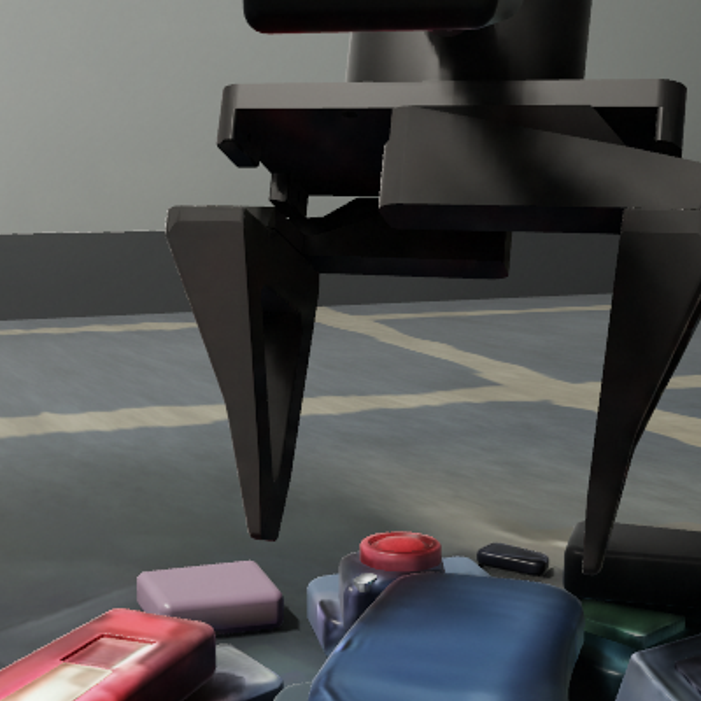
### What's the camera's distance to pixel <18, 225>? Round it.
Somewhere near 140 cm.

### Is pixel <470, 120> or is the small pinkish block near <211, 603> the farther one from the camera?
I think the small pinkish block near <211, 603>.

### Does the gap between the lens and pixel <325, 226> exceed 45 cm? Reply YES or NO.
NO

